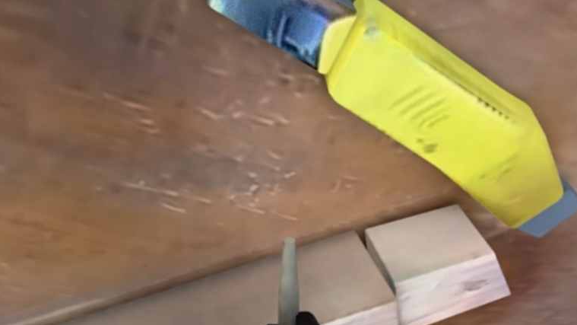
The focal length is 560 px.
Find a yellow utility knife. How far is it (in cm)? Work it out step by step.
Pixel: (353, 63)
Opposite edges: (364, 119), (425, 34)
Size in the image = sqrt((425 - 364)^2 + (119 - 34)^2) = 105 px
Physical size ≈ 3.1 cm
Distance from the camera = focal length * physical size / size in the image = 560 * 3.1 / 105 = 16.5 cm
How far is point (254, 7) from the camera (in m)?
0.14
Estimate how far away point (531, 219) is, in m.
0.23
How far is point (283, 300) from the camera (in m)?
0.10
